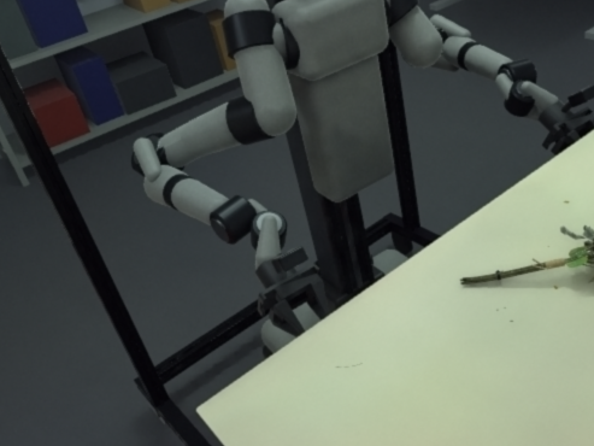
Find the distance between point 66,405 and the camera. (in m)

1.96 metres.

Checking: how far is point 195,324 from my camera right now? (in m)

2.13 metres.

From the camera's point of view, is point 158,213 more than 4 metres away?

No.

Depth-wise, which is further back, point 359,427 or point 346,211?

Point 346,211.

